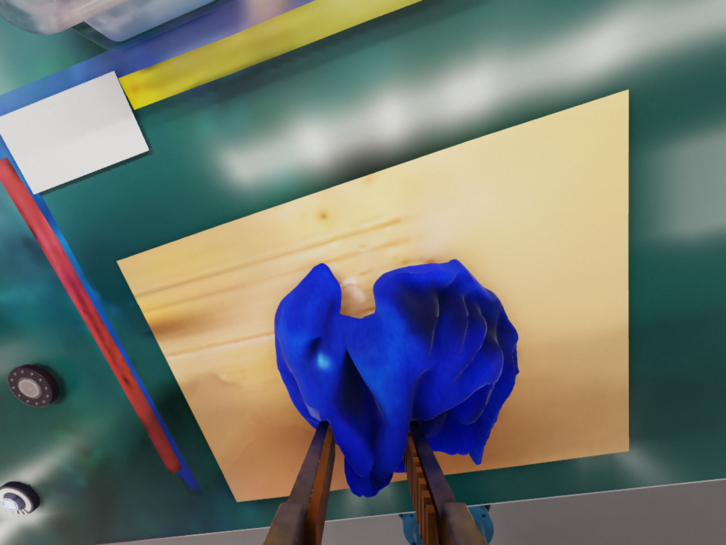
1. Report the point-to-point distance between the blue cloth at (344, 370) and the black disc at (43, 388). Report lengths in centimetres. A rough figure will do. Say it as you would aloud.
twenty-nine centimetres
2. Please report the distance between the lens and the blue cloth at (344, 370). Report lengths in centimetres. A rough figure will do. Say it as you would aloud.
eleven centimetres
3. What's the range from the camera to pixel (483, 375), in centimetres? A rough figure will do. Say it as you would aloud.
ten centimetres
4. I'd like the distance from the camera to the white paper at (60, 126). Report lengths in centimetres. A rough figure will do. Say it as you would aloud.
fourteen centimetres
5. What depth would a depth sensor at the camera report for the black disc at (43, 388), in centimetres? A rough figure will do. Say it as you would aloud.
nineteen centimetres
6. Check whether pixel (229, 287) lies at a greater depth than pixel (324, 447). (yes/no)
yes
